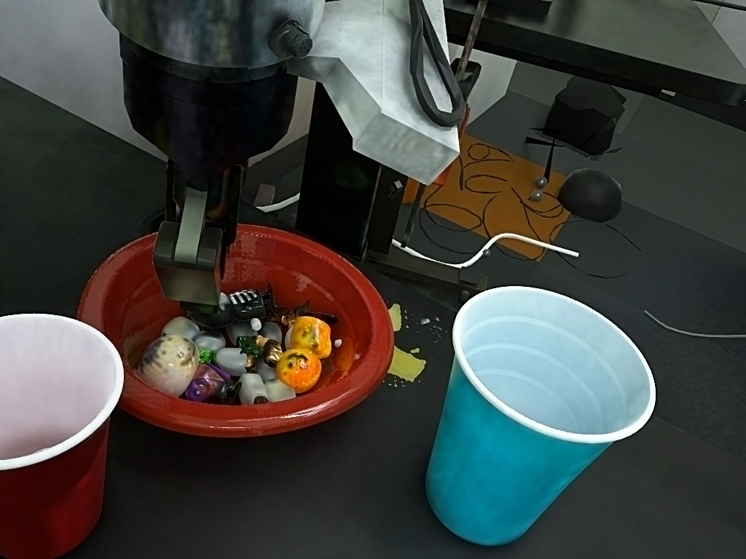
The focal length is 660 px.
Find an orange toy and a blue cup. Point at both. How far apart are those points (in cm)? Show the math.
Orange toy: pixel (299, 374), depth ≈ 39.1 cm
Blue cup: pixel (556, 352), depth ≈ 35.3 cm
Difference in the image plane ≈ 14.2 cm
Depth difference = 39.1 - 35.3 = 3.8 cm
Total distance = √(difference in the image plane² + depth difference²) = √(14.2² + 3.8²) = 14.7 cm
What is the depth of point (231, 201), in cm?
32.4
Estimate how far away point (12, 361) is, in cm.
29.0
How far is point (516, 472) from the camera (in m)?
0.300
